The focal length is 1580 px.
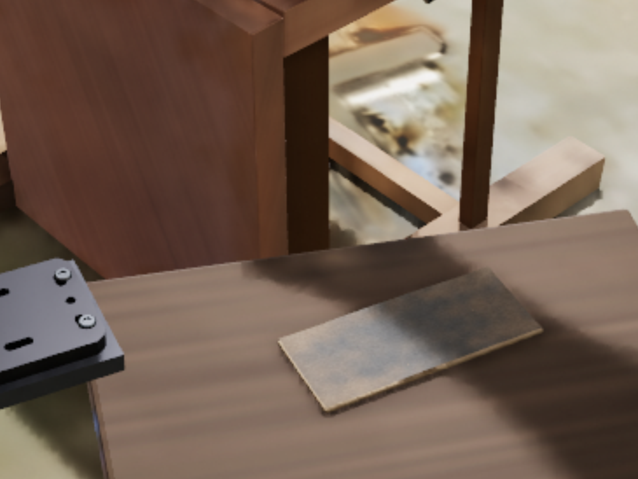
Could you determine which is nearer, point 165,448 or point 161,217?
point 165,448

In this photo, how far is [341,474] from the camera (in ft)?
2.94

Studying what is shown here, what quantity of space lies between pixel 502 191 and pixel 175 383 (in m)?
0.56

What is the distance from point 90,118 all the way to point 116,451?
0.43 meters

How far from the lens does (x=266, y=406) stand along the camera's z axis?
3.052 feet

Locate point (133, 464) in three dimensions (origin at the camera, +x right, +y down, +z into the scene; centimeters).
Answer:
(-10.4, 12.7, 89.4)

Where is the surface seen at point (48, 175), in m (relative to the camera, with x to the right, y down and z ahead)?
(-0.234, -0.055, 1.367)

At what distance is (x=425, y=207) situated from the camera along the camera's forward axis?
56.33 inches

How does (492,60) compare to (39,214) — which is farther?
(39,214)

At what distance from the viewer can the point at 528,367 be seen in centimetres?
96.2

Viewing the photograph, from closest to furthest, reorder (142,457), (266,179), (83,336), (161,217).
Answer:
(83,336)
(142,457)
(266,179)
(161,217)

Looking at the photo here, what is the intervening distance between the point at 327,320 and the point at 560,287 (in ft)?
0.51

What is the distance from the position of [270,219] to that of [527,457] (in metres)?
0.32

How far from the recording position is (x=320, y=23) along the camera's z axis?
3.596ft

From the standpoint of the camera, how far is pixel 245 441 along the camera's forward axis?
0.91 meters

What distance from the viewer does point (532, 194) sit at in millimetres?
1426

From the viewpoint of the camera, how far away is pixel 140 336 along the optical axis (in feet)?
3.18
